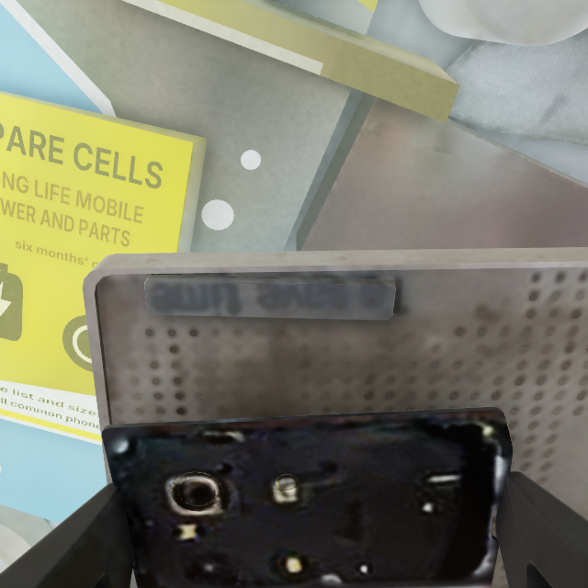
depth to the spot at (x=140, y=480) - 10 centimeters
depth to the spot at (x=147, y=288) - 12 centimeters
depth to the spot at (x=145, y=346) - 13 centimeters
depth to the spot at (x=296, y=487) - 10 centimeters
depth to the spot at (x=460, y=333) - 12 centimeters
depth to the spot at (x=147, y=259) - 12 centimeters
